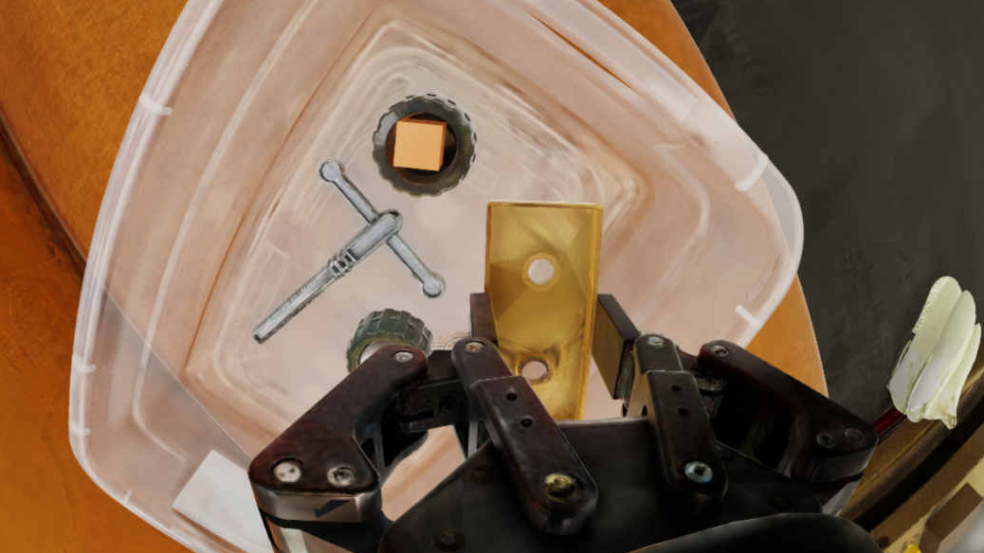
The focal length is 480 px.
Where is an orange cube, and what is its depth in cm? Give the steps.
Pixel: (416, 143)
Edges: (395, 141), (443, 146)
Span in the image = sqrt((443 - 395)^2 + (146 - 141)^2) = 48 px
Real span: about 2.6 cm
Depth = focal length * real span / span in the image = 480 * 2.6 / 48 = 26.0 cm
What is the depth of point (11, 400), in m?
0.238
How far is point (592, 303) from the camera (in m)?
0.164
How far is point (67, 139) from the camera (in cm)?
31.2
